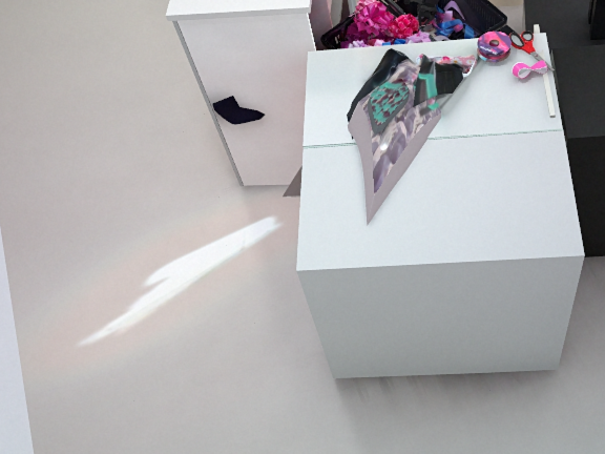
Looking through the camera, the point at 475,205 is about 7.8 feet away.
In camera coordinates, the folded black strip seen at 433,76 has a depth of 8.6 feet.
From where the picture was taken, the crimson bow seen at 409,23 is about 9.9 feet away.
The nearer to the camera, of the large hot pink bow seen at 366,18 and the point at 435,89, is the point at 435,89.
